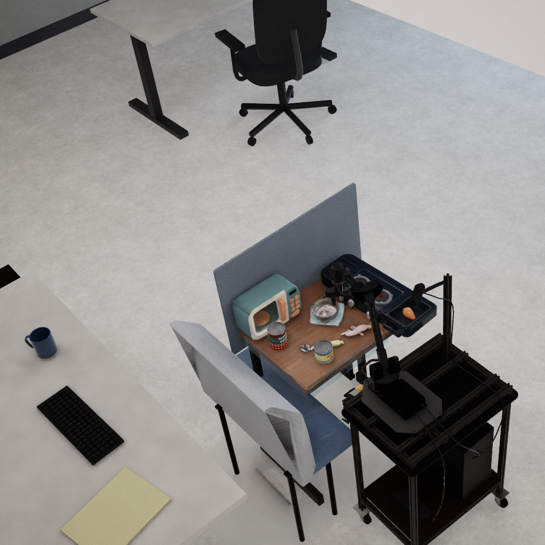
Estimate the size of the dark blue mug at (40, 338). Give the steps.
Real size ≈ 11.8 cm
Edge pixels: (33, 330), (53, 354)
Apparent size = √((53 − 33)² + (354 − 330)²) = 31 px
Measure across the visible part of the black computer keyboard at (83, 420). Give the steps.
Real size ≈ 13.4 cm
Edge pixels: (66, 438), (93, 410)
Apparent size = √((93 − 66)² + (438 − 410)²) = 39 px
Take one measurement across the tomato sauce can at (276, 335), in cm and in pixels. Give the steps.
Real size ≈ 10.4 cm
Edge pixels: (275, 322), (279, 350)
Apparent size = √((279 − 275)² + (350 − 322)²) = 28 px
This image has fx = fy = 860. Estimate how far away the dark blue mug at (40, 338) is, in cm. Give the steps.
Depth = focal length × real size ÷ apparent size = 860 × 11.8 ÷ 31 = 327.4 cm
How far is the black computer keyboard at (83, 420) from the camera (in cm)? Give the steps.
Depth = focal length × real size ÷ apparent size = 860 × 13.4 ÷ 39 = 295.5 cm
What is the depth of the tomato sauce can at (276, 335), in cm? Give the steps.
Depth = focal length × real size ÷ apparent size = 860 × 10.4 ÷ 28 = 319.4 cm
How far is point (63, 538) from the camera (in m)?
2.620
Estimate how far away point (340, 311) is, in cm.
316.1
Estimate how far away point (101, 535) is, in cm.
260.3
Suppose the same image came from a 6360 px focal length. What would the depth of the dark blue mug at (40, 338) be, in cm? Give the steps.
Depth = focal length × real size ÷ apparent size = 6360 × 11.8 ÷ 31 = 2420.9 cm
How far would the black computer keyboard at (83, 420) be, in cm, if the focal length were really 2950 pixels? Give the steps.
Depth = focal length × real size ÷ apparent size = 2950 × 13.4 ÷ 39 = 1013.6 cm
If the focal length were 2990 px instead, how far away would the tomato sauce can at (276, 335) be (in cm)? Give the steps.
Depth = focal length × real size ÷ apparent size = 2990 × 10.4 ÷ 28 = 1110.6 cm
